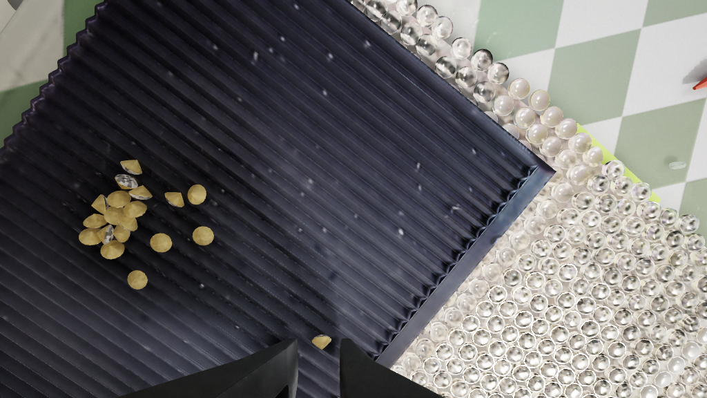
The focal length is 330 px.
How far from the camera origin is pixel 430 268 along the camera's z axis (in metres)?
0.109

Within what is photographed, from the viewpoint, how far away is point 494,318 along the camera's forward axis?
11.6 cm

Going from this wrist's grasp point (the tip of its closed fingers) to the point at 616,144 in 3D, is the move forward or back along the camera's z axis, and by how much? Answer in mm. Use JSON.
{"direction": "forward", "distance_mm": 27}

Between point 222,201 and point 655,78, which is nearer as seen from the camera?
point 222,201

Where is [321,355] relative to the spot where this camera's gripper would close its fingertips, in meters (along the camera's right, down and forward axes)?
(0.000, 0.003, 0.007)

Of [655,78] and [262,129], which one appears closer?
[262,129]

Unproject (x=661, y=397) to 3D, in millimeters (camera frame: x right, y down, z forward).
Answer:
(111, 72, 120)

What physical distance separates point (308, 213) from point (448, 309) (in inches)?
2.35

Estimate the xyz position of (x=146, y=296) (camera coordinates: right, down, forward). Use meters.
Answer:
(-0.068, 0.032, 0.108)

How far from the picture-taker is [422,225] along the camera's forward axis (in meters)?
0.108

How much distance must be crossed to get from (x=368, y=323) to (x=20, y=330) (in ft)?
0.384

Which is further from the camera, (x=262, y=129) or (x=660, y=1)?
(x=660, y=1)

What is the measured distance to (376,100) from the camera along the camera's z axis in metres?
0.102

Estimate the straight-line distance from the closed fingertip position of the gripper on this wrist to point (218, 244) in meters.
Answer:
0.049

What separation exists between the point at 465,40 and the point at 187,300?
0.405 ft

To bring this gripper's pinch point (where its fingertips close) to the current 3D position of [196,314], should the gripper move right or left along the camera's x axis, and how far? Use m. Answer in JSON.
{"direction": "left", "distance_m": 0.042}

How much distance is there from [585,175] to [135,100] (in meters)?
0.146

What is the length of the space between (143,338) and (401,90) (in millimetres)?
117

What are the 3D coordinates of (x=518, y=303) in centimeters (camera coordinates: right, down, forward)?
(5.7, 3.6, 11.5)

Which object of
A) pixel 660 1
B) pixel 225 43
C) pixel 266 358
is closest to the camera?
pixel 266 358

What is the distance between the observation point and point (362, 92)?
10.2 centimetres

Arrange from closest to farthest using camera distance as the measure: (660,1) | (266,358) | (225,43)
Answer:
(266,358) → (225,43) → (660,1)

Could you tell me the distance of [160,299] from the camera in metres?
0.109

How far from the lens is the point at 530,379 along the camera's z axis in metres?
0.119

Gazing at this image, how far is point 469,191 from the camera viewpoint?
0.105 metres

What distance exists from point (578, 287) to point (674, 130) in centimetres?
7.9

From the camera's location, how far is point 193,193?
10.1cm
